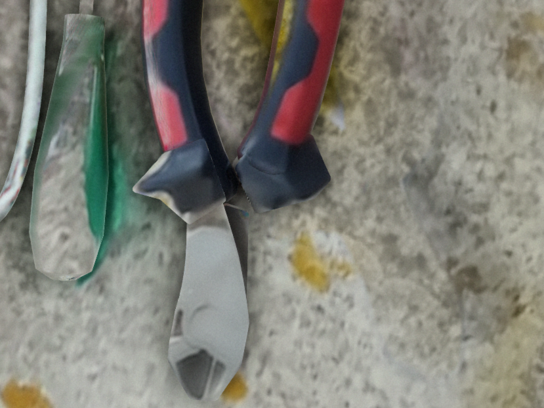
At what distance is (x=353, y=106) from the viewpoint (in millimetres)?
295

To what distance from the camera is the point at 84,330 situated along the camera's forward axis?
11.91 inches

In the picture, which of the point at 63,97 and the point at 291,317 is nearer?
the point at 63,97

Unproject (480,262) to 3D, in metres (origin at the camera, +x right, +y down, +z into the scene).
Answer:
(0.070, 0.020, 0.300)

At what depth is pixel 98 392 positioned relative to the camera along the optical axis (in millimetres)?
305

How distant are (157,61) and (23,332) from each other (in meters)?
0.10

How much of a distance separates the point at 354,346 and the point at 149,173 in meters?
0.09

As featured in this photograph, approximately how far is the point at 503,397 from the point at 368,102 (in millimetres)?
111

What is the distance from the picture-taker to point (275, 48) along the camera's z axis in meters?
0.28

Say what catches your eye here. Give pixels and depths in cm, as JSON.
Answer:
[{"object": "green handled screwdriver", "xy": [80, 153], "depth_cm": 27.6}]

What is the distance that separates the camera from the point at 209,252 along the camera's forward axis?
0.28m

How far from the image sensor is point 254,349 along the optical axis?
30.3 cm

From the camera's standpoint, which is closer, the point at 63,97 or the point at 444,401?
the point at 63,97

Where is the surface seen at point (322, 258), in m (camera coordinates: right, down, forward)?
(0.017, 0.018, 0.300)

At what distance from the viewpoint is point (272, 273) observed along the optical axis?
301 mm

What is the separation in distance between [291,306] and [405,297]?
39 millimetres

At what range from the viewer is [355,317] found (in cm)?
30.2

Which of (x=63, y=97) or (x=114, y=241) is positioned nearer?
(x=63, y=97)
